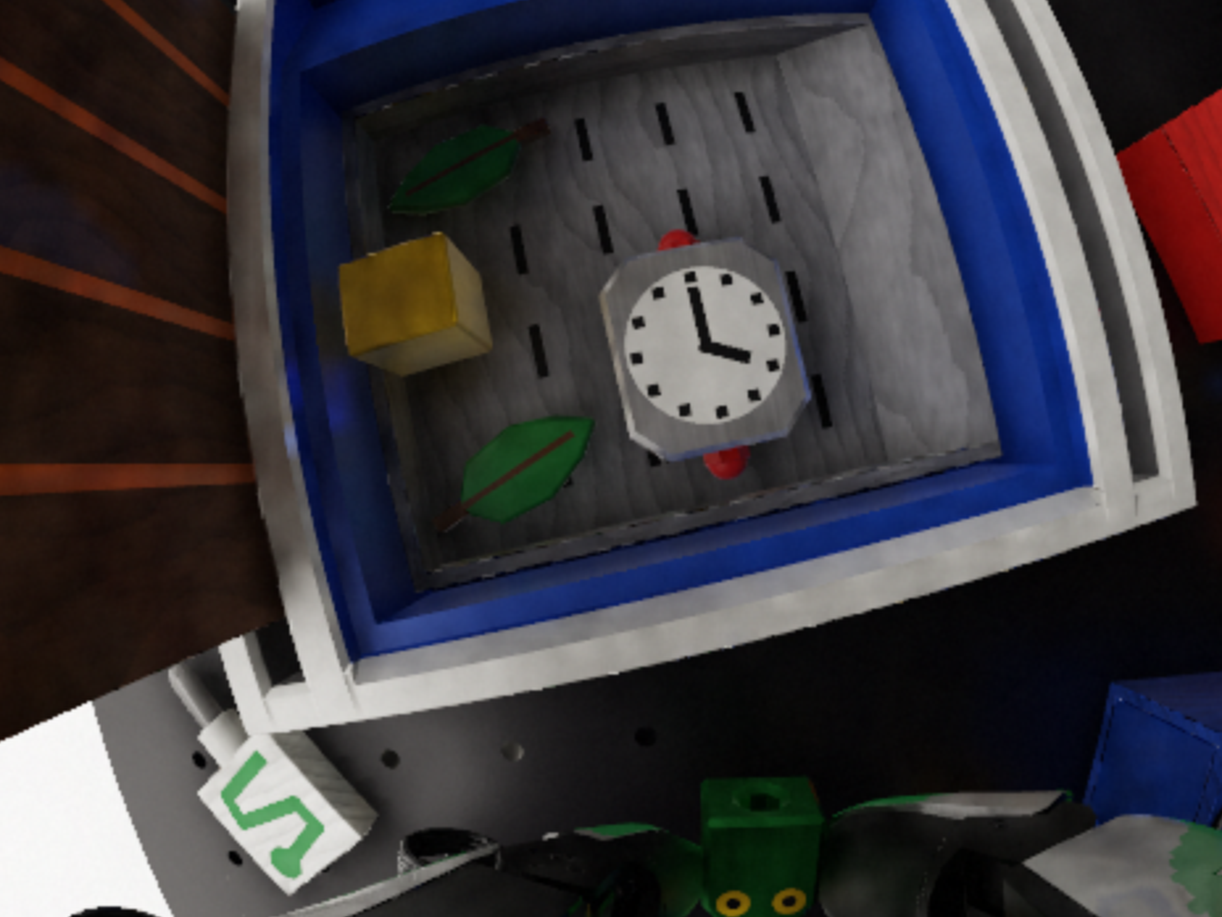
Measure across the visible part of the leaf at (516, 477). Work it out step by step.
Physical span ≈ 1.4 cm
Edges: (495, 435), (532, 508)
Span in the image = √((532 - 495)² + (508 - 435)²) = 82 px
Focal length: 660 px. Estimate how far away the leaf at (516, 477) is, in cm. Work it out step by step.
Distance = focal length · physical span / span in the image = 660 · 1.4 / 82 = 11.3 cm
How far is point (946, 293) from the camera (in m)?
0.109
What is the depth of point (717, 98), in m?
0.113
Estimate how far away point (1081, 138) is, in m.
0.089
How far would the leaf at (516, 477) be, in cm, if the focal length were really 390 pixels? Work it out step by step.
Distance = focal length · physical span / span in the image = 390 · 1.4 / 82 = 6.7 cm
